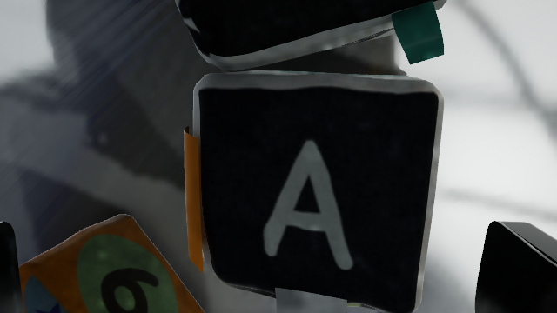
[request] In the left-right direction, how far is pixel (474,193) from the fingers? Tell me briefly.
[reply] Probably 9.7 centimeters to the right.
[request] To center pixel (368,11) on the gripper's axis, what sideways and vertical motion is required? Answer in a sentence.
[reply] The offset is 3.2 centimeters to the right and 5.2 centimeters up.
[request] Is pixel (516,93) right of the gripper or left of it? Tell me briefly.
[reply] Going by the photo, right.
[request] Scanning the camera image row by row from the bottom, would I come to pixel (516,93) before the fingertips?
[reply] No.
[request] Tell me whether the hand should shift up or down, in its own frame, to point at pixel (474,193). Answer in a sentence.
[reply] In the gripper frame, pointing straight at pixel (474,193) requires the gripper to move down.
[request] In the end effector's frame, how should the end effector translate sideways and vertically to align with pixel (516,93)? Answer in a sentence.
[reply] The in-plane displacement from the gripper axis to pixel (516,93) amounts to 11.0 centimeters to the right and 2.4 centimeters up.
